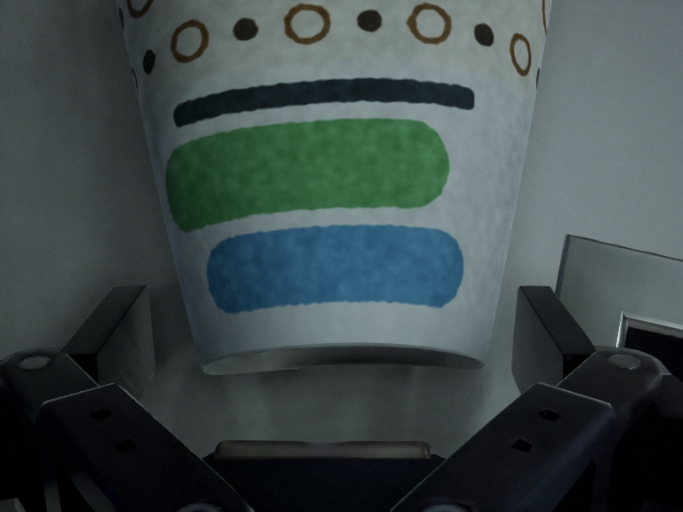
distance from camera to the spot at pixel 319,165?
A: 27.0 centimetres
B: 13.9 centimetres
B: 13.9 centimetres

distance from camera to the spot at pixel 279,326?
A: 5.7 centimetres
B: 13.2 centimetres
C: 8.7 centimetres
B: 13.2 centimetres

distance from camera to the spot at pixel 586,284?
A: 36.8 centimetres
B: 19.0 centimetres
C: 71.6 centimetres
B: 19.0 centimetres

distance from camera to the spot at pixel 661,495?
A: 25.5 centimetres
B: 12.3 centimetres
B: 12.3 centimetres

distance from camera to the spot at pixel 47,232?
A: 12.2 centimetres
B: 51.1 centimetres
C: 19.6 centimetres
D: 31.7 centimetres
C: 19.6 centimetres

